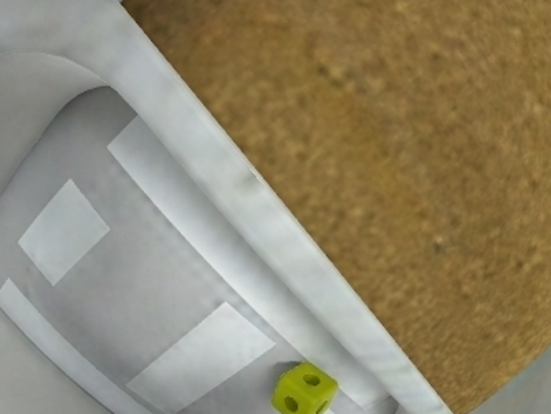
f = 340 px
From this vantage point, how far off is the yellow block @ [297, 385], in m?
0.207
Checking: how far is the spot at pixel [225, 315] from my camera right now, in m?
0.224
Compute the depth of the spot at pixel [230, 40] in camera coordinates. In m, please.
0.183
